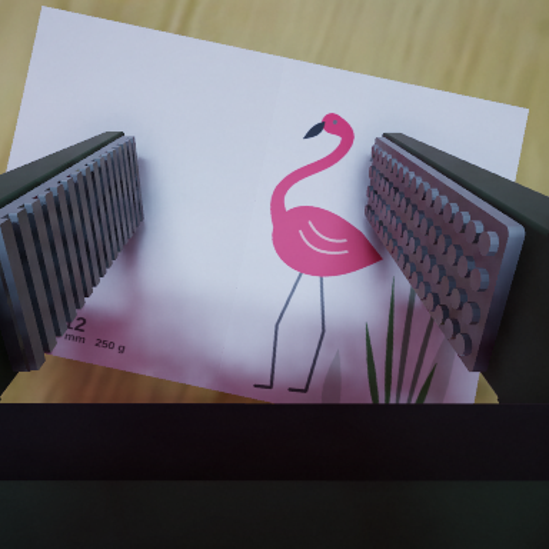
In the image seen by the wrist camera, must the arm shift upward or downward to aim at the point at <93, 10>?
Up.

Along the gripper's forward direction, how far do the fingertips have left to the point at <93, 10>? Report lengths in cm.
Approx. 2.7 centimetres.

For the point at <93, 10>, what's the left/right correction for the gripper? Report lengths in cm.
Left 4.5 centimetres.

